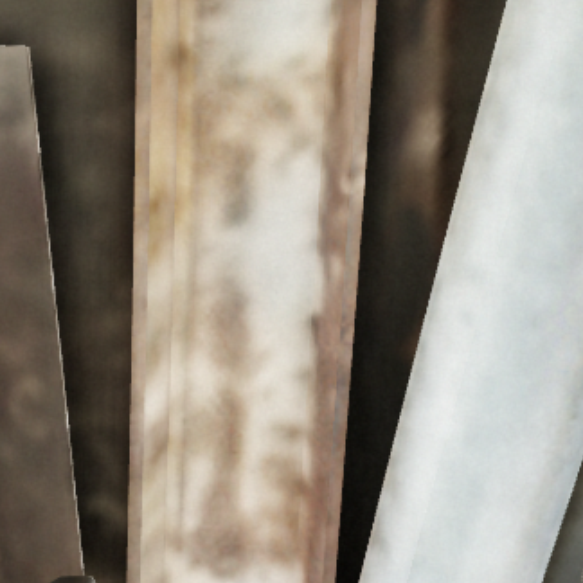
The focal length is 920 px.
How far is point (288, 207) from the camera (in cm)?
17.6
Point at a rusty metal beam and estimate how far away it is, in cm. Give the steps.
Position in the image: (243, 412)
Endpoints: (131, 334), (352, 338)
Span in pixels = √((352 − 131)² + (338 − 334)²) = 221 px
Real span ≈ 4.2 cm
Distance from the camera = focal length × real span / span in pixels = 920 × 4.2 / 221 = 17.5 cm
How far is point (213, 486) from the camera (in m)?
0.19
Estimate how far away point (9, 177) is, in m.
0.17
